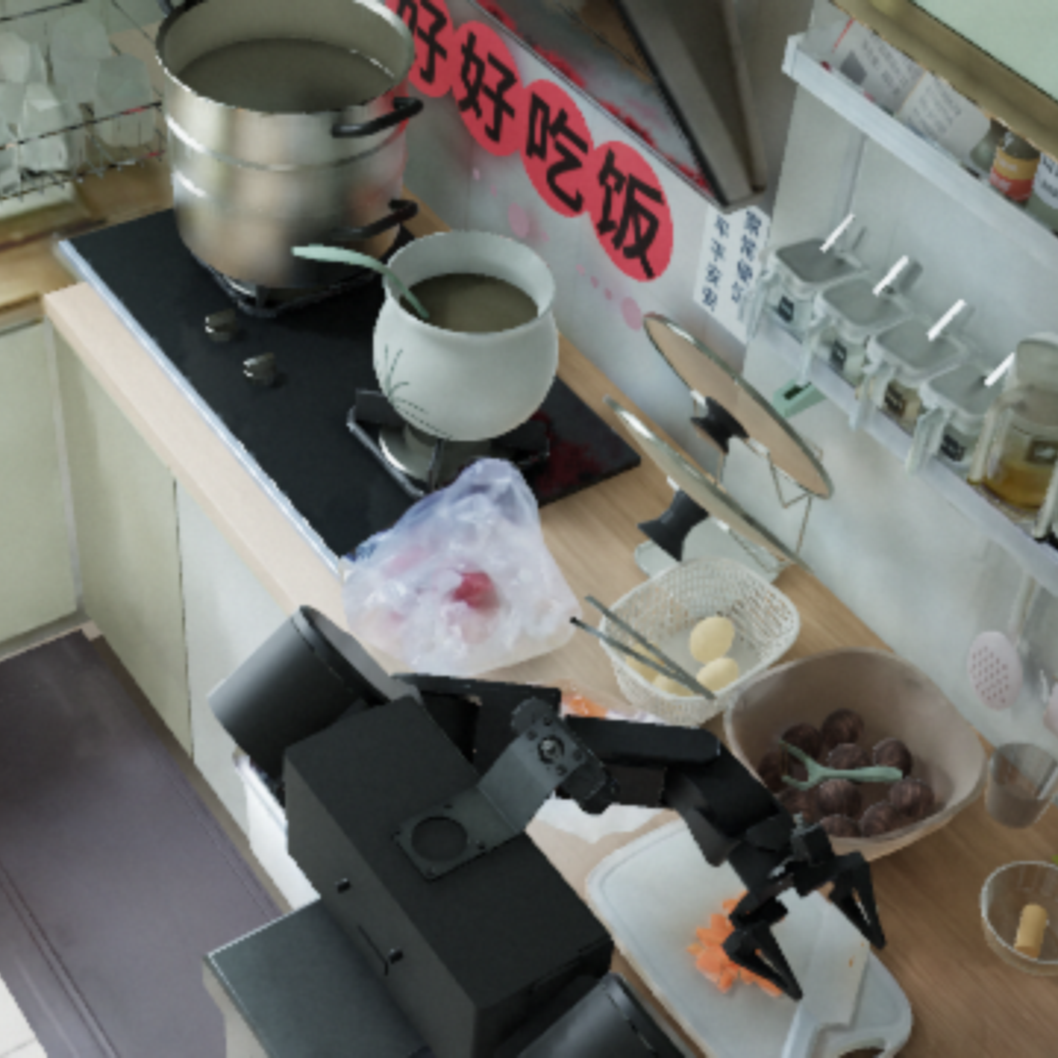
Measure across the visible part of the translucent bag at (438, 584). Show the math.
True size ≈ 24.0 cm
Edge pixels: (346, 625), (543, 540)
Size in pixels = √((543 - 346)² + (625 - 540)²) = 215 px
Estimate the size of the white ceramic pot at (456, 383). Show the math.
True size ≈ 25.3 cm
Edge pixels: (465, 232), (465, 440)
Size in pixels = 440 - 232 = 208 px
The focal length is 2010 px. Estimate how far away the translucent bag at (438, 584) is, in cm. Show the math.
Depth = focal length · true size / size in pixels = 2010 · 24.0 / 215 = 224.4 cm
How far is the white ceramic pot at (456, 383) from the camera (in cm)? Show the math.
Depth = focal length · true size / size in pixels = 2010 · 25.3 / 208 = 244.5 cm
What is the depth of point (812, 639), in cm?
231.3
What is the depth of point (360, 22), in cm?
259.8
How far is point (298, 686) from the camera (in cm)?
150.6
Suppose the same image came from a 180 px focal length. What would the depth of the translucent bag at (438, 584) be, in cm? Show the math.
Depth = focal length · true size / size in pixels = 180 · 24.0 / 215 = 20.1 cm
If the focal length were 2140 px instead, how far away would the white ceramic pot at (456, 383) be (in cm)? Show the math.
Depth = focal length · true size / size in pixels = 2140 · 25.3 / 208 = 260.3 cm
